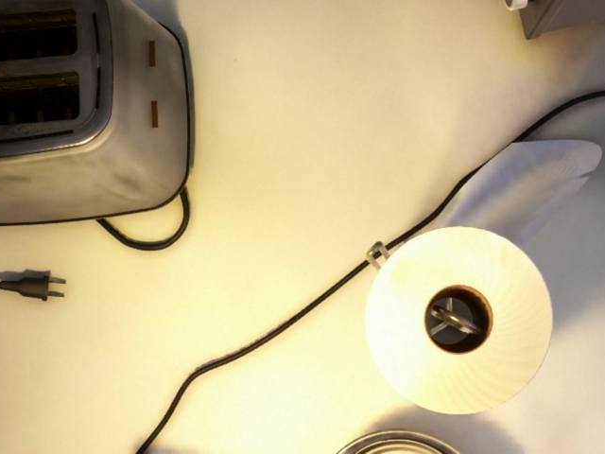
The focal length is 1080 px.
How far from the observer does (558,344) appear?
0.92 meters

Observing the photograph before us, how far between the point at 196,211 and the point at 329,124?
0.468 ft

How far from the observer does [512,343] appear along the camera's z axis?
64.9cm

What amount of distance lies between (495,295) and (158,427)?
1.336 feet

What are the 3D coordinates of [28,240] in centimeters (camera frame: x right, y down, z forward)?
(-24.9, 1.2, 98.8)

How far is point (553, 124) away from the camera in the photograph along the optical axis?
0.94m

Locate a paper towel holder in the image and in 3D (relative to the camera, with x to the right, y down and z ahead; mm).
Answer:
(455, 319), at (93, 56, 661)

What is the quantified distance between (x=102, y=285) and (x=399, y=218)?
0.894 feet

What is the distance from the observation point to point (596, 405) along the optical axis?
0.92m

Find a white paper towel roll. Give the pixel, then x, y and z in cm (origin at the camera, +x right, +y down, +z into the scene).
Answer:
(435, 265), at (8.1, 2.3, 65.9)

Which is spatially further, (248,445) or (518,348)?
(248,445)

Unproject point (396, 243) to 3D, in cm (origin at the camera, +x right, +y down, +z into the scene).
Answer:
(8.2, 1.4, 94.3)

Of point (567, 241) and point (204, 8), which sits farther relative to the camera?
point (204, 8)

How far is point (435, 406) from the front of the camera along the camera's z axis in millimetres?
649

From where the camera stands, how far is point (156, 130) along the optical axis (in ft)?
2.90

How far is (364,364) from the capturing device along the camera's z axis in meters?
0.94

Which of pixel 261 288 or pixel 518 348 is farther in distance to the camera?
pixel 261 288

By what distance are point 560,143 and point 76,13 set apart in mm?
417

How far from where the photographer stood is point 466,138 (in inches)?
37.44
